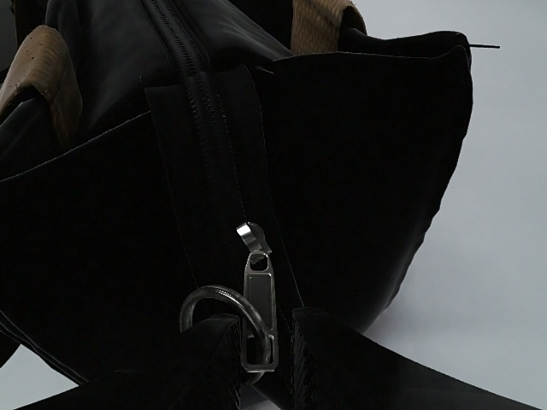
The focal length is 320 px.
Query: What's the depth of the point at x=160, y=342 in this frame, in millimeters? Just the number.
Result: 114
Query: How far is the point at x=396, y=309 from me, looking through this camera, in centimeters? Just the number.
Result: 23
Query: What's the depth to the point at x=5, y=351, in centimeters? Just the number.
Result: 66
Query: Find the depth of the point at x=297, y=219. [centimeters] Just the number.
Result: 12
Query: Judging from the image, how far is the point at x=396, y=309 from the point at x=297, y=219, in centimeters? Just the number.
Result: 15
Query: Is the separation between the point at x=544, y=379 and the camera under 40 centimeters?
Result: yes
